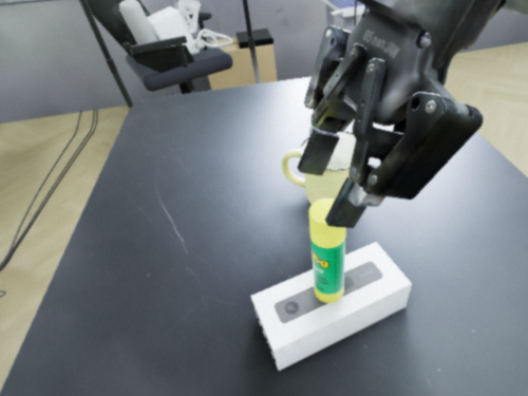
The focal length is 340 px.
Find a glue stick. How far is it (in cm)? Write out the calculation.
Location: (326, 274)
Opposite edges: (313, 270), (344, 270)
Size in pixels = 344 - 313 = 31 px
Actual size ≈ 2.8 cm
Distance from the camera = focal length * actual size / size in pixels = 340 * 2.8 / 31 = 30.7 cm
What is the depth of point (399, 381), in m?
0.32
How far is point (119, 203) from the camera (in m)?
0.54
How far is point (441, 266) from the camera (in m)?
0.41
